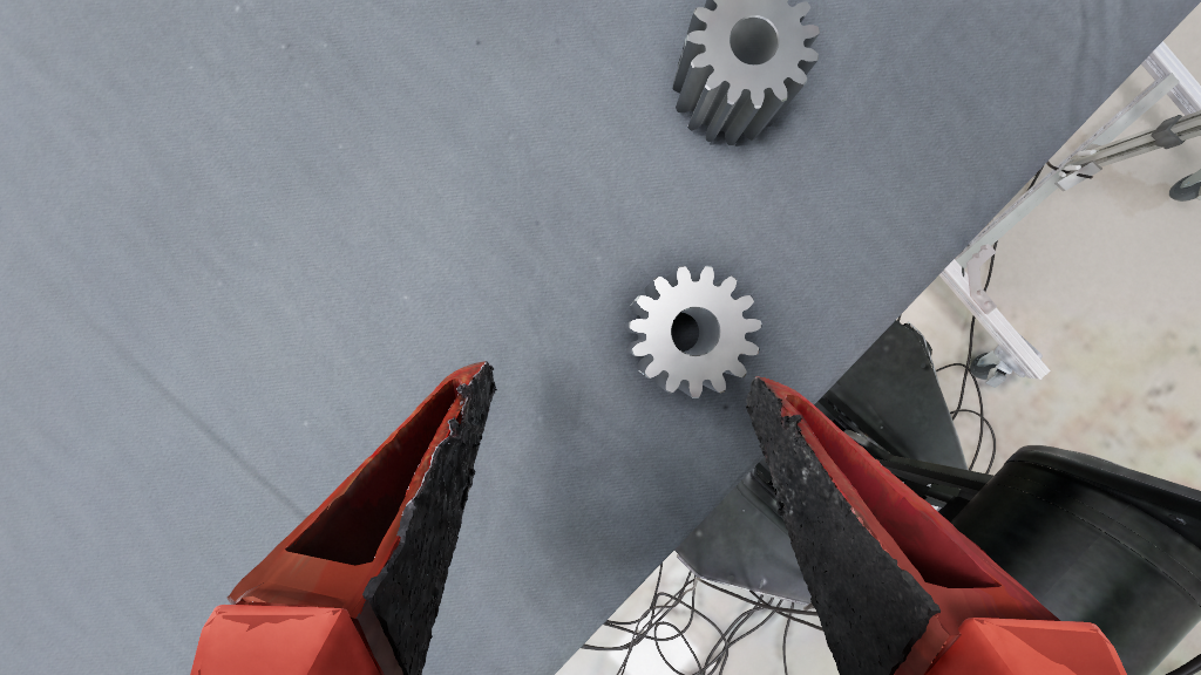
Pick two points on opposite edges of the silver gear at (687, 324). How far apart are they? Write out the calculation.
True size ≈ 4.3 cm
Edges: (647, 284), (740, 377)
Size in the image = √((740 - 647)² + (377 - 284)²) = 132 px
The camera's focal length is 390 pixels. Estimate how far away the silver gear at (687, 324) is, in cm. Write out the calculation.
Distance = focal length · true size / size in the image = 390 · 4.3 / 132 = 12.7 cm
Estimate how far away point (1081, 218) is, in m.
1.053
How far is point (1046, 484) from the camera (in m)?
0.311
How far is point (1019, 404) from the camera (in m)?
1.054
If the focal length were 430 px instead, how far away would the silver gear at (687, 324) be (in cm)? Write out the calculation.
Distance = focal length · true size / size in the image = 430 · 4.3 / 132 = 14.0 cm
